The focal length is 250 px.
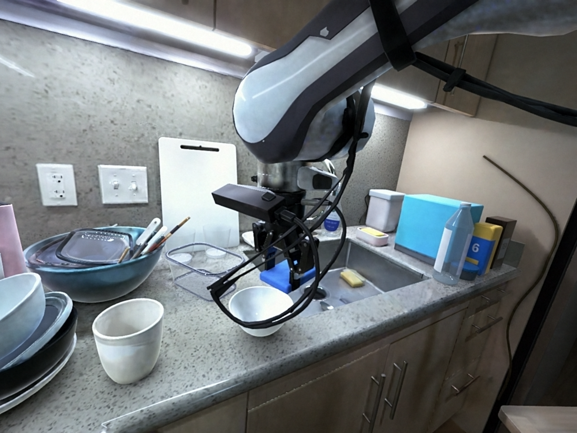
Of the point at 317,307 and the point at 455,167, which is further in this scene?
the point at 455,167

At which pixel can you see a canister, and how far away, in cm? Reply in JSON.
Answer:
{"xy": [379, 204], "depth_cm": 126.2}

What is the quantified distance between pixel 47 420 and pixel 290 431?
0.438 meters

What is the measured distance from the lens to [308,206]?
1147 mm

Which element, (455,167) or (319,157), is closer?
(319,157)

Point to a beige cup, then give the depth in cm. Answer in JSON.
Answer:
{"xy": [136, 326], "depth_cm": 41.6}

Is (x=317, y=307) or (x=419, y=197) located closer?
(x=317, y=307)

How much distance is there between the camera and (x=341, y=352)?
21.76 inches

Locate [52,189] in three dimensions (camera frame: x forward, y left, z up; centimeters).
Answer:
(68.3, 65.6, 7.5)

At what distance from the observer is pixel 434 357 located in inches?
33.19

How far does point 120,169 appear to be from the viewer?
29.24 inches

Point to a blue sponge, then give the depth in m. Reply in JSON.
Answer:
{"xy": [277, 279], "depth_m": 0.438}

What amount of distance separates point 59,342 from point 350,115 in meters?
0.484

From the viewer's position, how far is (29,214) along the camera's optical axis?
26.47 inches

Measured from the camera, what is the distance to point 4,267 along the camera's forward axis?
41.0 centimetres

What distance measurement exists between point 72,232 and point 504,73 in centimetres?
154.6

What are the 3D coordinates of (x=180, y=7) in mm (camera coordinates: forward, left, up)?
(472, 208, 402)

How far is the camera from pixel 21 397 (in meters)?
0.305

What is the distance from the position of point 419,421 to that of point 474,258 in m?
0.659

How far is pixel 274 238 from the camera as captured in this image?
43.4 centimetres
